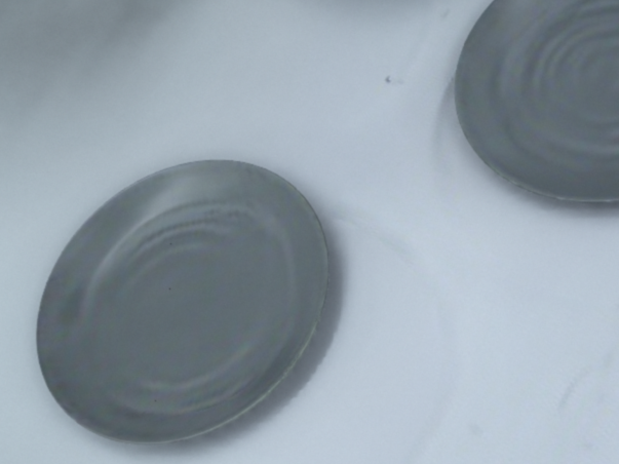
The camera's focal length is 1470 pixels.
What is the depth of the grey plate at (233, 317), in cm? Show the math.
Real span ~ 18.4 cm
Edges: (59, 405), (306, 199)
Span in the image = sqrt((306 - 59)**2 + (405 - 199)**2) = 322 px
Distance = focal length * real span / span in the image = 1470 * 18.4 / 322 = 84.0 cm
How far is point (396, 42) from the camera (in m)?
0.921
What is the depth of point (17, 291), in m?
0.916
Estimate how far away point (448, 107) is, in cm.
88.2
